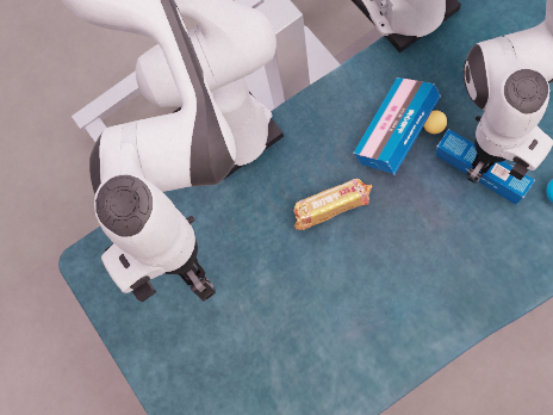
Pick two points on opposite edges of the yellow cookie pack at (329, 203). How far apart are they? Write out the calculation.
Physical size ≈ 17.5 cm
Edge pixels: (295, 217), (372, 186)
Apparent size = √((372 − 295)² + (217 − 186)²) = 83 px
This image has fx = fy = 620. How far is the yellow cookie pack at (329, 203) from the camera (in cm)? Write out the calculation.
Distance from the camera = focal length × physical size ÷ apparent size = 620 × 17.5 ÷ 83 = 130.7 cm
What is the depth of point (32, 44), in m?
2.447
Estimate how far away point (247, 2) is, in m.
2.148
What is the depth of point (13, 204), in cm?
229.1
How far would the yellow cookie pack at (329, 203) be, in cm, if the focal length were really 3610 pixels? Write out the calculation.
Distance from the camera = focal length × physical size ÷ apparent size = 3610 × 17.5 ÷ 83 = 761.1 cm
